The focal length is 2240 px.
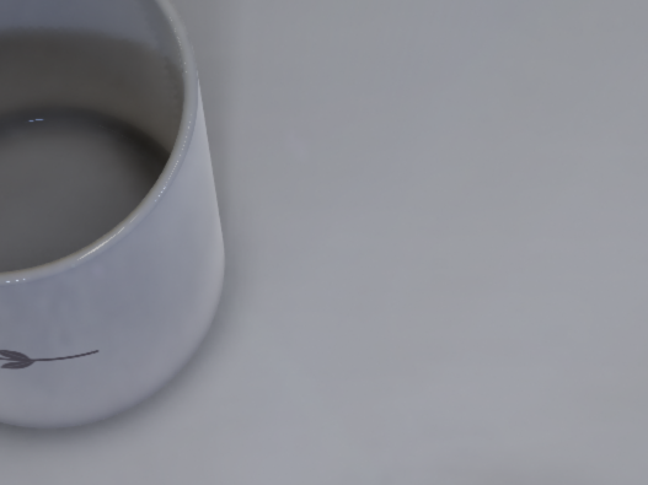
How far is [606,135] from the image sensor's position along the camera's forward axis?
54.7 centimetres

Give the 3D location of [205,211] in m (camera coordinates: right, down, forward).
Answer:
(-0.025, -0.007, 0.481)

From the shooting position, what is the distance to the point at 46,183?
0.537 m

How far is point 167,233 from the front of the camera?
45.4 cm

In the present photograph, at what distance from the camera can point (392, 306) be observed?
53.2 cm

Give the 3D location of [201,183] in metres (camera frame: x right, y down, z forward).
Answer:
(-0.026, -0.012, 0.466)

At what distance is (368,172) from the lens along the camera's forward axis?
54.4 centimetres

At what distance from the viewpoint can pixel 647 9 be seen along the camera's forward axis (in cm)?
55.9

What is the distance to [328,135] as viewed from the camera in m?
0.548

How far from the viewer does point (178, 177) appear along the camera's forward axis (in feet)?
1.450

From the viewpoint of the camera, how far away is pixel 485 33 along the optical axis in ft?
1.829

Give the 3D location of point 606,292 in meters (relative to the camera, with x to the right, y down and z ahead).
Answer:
(0.067, 0.012, 0.532)
